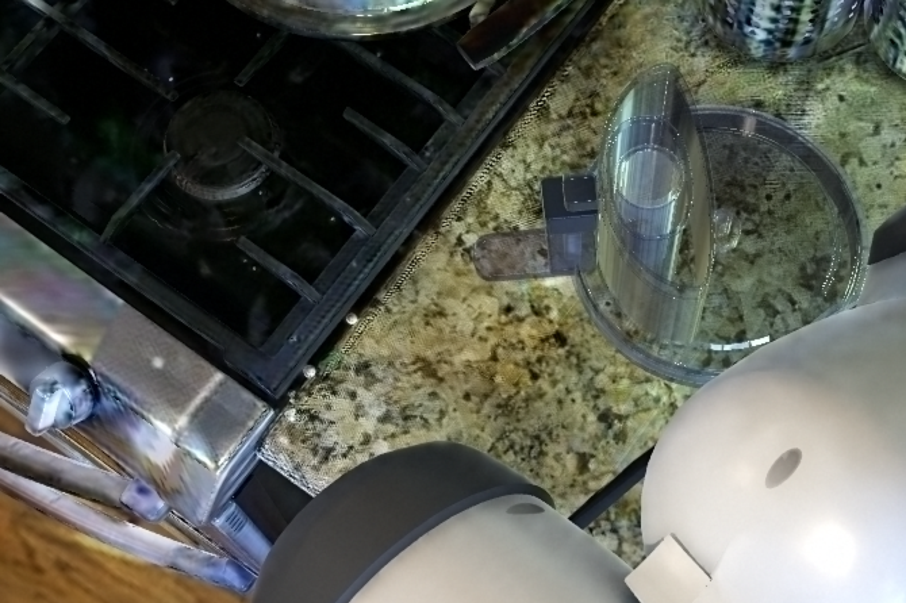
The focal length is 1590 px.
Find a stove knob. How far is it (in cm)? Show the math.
Pixel: (61, 386)
Edge pixels: (28, 411), (88, 381)
Span in pixels = sqrt((88 - 28)^2 + (411 - 381)^2) = 67 px
Real span ≈ 4.3 cm
Depth = focal length * real span / span in pixels = 1590 * 4.3 / 67 = 102.0 cm
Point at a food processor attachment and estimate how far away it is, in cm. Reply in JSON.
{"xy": [667, 203], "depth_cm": 94.3}
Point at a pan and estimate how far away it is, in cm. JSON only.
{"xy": [521, 19], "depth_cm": 99.4}
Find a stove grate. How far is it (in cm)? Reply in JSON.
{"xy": [430, 183], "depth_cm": 107.8}
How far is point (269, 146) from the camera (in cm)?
111.8
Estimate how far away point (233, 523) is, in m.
1.11
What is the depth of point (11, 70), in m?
1.11
